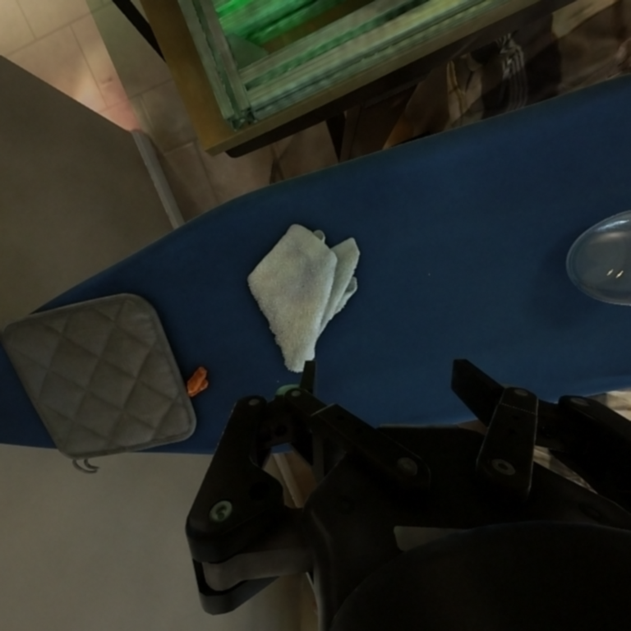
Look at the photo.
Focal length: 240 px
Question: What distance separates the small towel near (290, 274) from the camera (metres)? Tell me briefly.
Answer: From the lens, the small towel near (290, 274) is about 0.265 metres away.

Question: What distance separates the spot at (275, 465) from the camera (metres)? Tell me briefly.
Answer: From the lens, the spot at (275, 465) is about 1.343 metres away.

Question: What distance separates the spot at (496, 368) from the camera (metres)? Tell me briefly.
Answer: From the lens, the spot at (496, 368) is about 0.303 metres away.

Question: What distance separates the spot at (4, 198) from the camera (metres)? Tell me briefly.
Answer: From the lens, the spot at (4, 198) is about 0.506 metres away.

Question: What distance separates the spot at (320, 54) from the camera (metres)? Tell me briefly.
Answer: From the lens, the spot at (320, 54) is about 0.289 metres away.

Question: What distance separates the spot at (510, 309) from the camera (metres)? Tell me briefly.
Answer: From the lens, the spot at (510, 309) is about 0.286 metres away.

